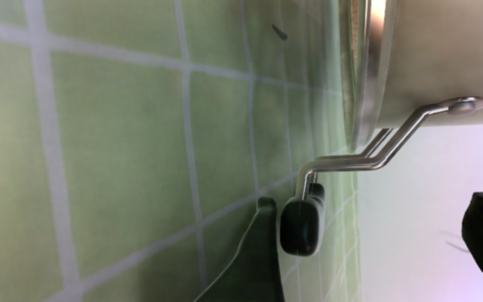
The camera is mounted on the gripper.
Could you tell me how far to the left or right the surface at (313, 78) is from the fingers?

left by 4 mm

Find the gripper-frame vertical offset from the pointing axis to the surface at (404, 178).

down by 74 mm

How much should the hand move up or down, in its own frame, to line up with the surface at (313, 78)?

up by 31 mm

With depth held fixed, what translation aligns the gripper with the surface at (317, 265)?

left by 1 mm and down by 77 mm

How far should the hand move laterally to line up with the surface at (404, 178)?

right by 104 mm

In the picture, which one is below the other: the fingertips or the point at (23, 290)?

the point at (23, 290)

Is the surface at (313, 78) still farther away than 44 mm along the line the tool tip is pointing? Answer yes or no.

yes

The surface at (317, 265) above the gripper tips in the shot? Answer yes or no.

no

